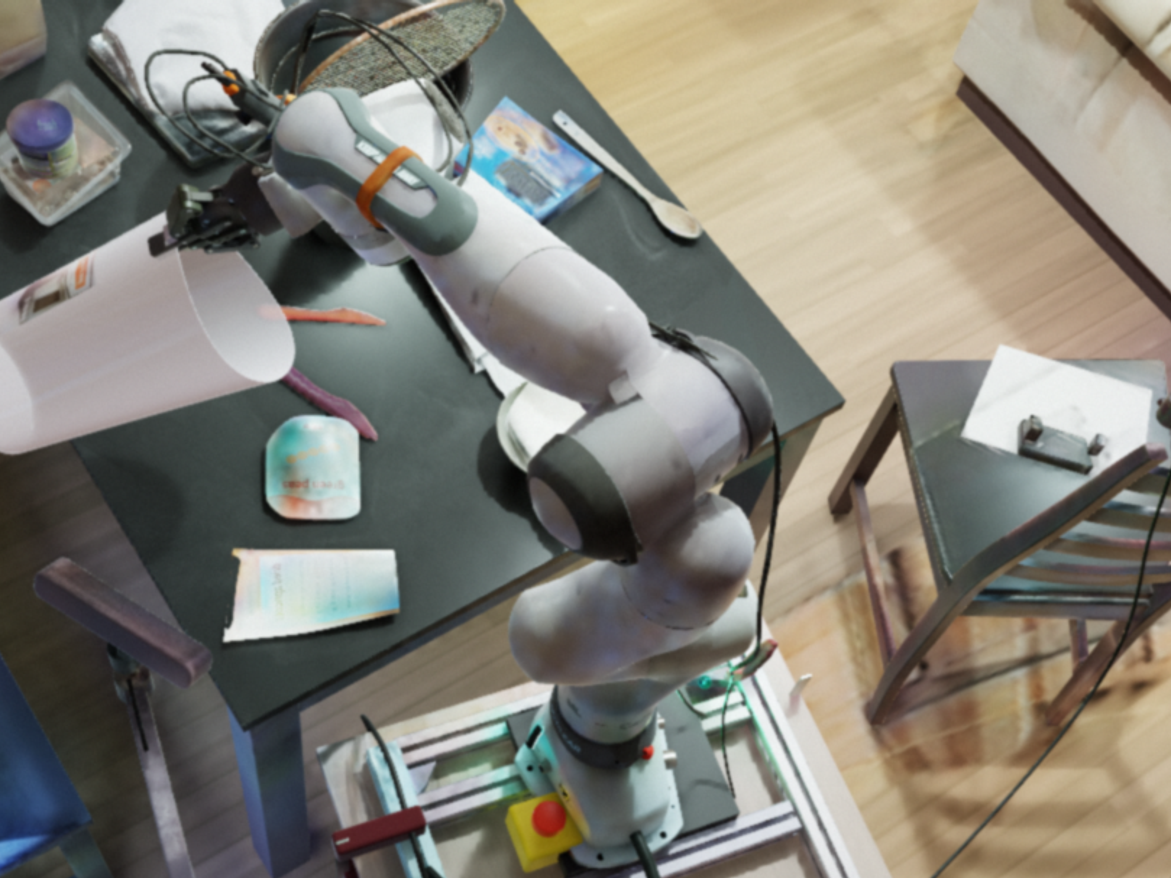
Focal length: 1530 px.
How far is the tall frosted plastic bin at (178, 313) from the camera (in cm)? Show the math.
Physical span ≈ 19.2 cm
Edge pixels: (88, 253), (136, 419)
Span in the image = sqrt((136 - 88)^2 + (419 - 253)^2) = 173 px
Distance = focal length * physical span / span in the image = 1530 * 19.2 / 173 = 169.8 cm
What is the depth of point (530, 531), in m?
1.998
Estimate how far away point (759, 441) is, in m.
1.249
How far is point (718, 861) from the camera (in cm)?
181.8
